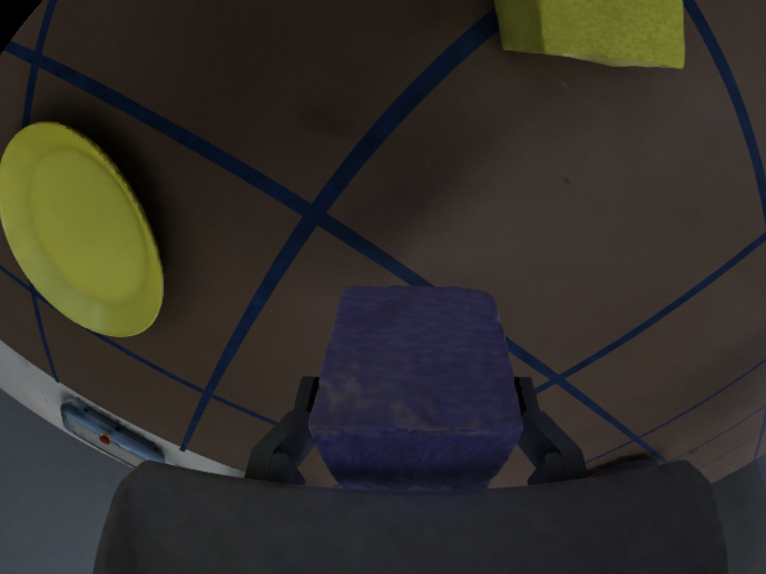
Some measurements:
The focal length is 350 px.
Say how far the tool tip is from the yellow block @ (560, 9). Round it. approximately 5 inches
Give the lateral move that would center the gripper on the yellow plate @ (69, 247). Round it. 11 inches left
how far forward along the approach axis is the yellow plate @ (69, 247) relative to the finger tips
Round it. approximately 3 inches
